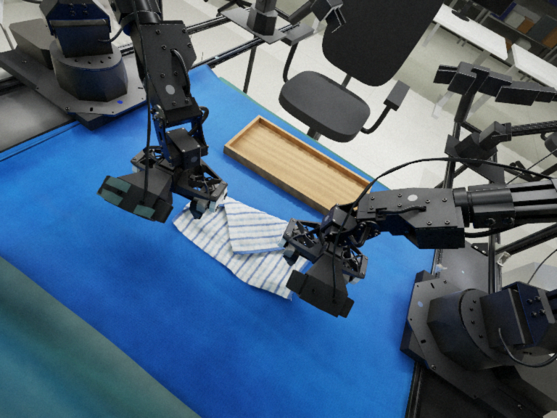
Input: please estimate depth for the wooden tray wall near (323,209)
[1] 62 cm
[2] 33 cm
Output: 1
Input: Is pixel (131,286) less than 89 cm away from where the picture was taken?
[1] No
[2] Yes
Output: 2
Input: Work out how far pixel (67,170) is from the camera's viewpoint.
[1] 85 cm
[2] 51 cm
Output: 2
Input: What is the Euclidean distance between the wooden tray wall near (323,209) and pixel (131,286)?
[1] 87 cm
[2] 42 cm
Output: 2
Input: distance camera pixel (230,325)
[1] 77 cm
[2] 44 cm
Output: 2
Input: What distance is pixel (357,125) from the camera at?
[1] 618 cm
[2] 138 cm
[3] 228 cm
[4] 375 cm
Output: 2
